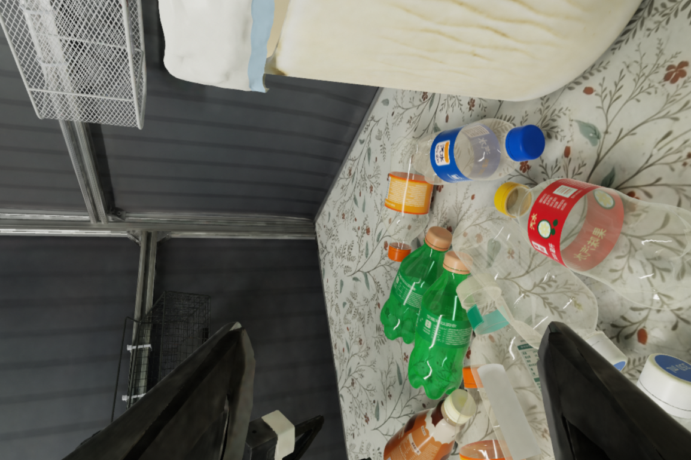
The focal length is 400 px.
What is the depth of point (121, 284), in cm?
82.8
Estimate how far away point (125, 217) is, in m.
0.861
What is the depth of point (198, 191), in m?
0.871
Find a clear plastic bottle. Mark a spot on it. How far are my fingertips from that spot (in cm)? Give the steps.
Where the fingertips would meet: at (392, 343), depth ≈ 10.0 cm
Clear plastic bottle: at (624, 234), depth ≈ 22.8 cm
Ahead = object depth - fingertip depth = 22.8 - 10.0 = 12.8 cm
Right of the fingertips ≈ 13.7 cm
Down from the fingertips ≈ -2.0 cm
Distance = √(ahead² + right² + down²) = √(12.8² + 13.7² + (-2.0)²) = 18.9 cm
